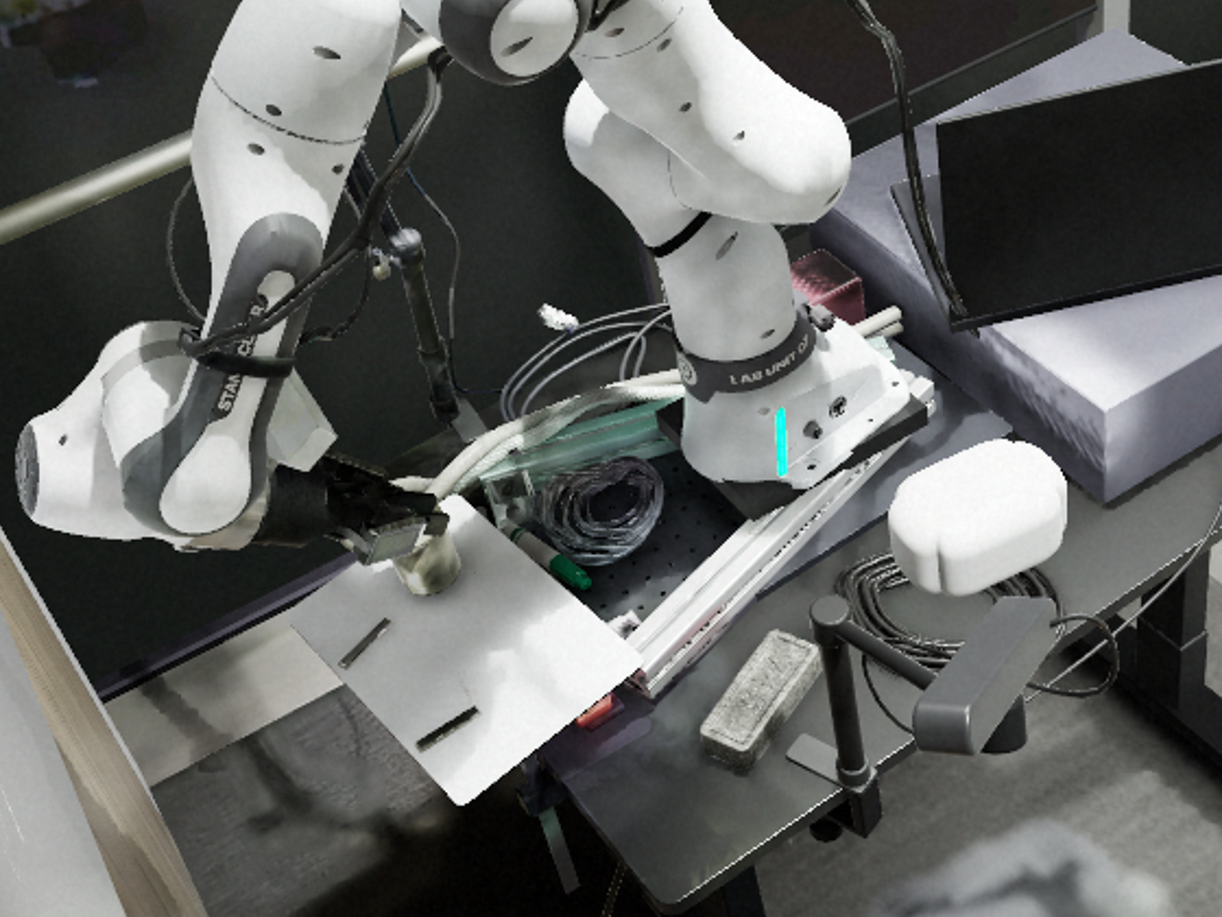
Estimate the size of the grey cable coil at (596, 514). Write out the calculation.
Real size ~ 11.8 cm
Opposite edges: (544, 530), (663, 495)
Size in the image = sqrt((663 - 544)**2 + (530 - 495)**2) = 124 px
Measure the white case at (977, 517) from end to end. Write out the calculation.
Real size ~ 16.4 cm
Opposite edges: (893, 556), (1064, 478)
Size in the image = sqrt((1064 - 893)**2 + (556 - 478)**2) = 188 px
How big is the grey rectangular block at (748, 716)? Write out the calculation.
Real size ~ 13.0 cm
Opposite edges: (718, 759), (802, 640)
Size in the image = sqrt((802 - 718)**2 + (759 - 640)**2) = 146 px
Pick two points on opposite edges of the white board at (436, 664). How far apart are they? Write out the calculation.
Real size ~ 20.1 cm
Opposite edges: (377, 720), (542, 567)
Size in the image = sqrt((542 - 377)**2 + (720 - 567)**2) = 225 px
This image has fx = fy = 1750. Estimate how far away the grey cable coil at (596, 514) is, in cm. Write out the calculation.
Distance = focal length * real size / size in the image = 1750 * 11.8 / 124 = 166.5 cm
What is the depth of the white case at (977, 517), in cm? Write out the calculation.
Distance = focal length * real size / size in the image = 1750 * 16.4 / 188 = 152.7 cm
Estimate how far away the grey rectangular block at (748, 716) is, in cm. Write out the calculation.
Distance = focal length * real size / size in the image = 1750 * 13.0 / 146 = 155.8 cm
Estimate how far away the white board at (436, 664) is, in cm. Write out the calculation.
Distance = focal length * real size / size in the image = 1750 * 20.1 / 225 = 156.3 cm
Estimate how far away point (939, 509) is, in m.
1.51
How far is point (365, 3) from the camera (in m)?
1.12
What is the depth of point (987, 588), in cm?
156.5
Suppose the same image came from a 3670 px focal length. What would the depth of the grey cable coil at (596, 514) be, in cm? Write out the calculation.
Distance = focal length * real size / size in the image = 3670 * 11.8 / 124 = 349.2 cm
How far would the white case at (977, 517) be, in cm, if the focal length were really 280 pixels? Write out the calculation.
Distance = focal length * real size / size in the image = 280 * 16.4 / 188 = 24.4 cm
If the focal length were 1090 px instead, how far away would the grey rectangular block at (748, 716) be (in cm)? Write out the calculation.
Distance = focal length * real size / size in the image = 1090 * 13.0 / 146 = 97.1 cm
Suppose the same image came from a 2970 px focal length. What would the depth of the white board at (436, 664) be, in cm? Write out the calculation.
Distance = focal length * real size / size in the image = 2970 * 20.1 / 225 = 265.3 cm
